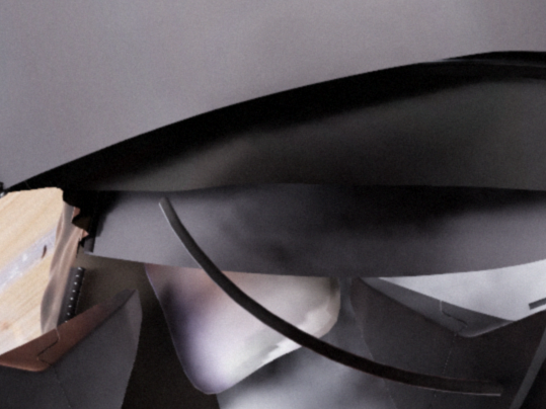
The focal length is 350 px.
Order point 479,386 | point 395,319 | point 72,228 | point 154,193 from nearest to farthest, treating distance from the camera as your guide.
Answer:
point 479,386, point 395,319, point 154,193, point 72,228

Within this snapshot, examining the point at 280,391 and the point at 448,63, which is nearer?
the point at 448,63

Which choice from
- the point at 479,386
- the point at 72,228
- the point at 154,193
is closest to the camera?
the point at 479,386

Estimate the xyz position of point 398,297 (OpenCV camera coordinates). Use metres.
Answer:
(0.033, 0.024, 0.086)

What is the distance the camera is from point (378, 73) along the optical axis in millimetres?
73

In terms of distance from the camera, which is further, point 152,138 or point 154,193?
point 154,193

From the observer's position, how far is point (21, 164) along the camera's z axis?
0.06 metres

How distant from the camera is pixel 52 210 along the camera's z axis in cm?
24.5

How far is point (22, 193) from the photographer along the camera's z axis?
0.26 metres

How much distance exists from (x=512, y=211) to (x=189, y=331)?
11.2cm

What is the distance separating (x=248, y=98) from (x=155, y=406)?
0.392 ft

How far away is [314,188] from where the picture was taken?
0.329ft

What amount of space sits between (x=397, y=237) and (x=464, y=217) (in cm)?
2.1

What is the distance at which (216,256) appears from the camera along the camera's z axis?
0.10m

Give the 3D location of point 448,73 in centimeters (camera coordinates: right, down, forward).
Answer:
(4.0, -2.8, 6.8)

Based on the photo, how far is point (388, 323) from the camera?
0.284 ft

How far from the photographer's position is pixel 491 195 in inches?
3.56

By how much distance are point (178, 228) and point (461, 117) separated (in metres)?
0.06

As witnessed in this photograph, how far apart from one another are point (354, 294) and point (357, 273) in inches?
0.90

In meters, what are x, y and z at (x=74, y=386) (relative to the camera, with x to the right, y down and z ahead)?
(-0.040, 0.038, 0.058)

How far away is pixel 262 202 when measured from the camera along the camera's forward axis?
101 millimetres

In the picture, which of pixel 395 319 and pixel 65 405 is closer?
pixel 65 405

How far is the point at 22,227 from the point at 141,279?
0.19 m
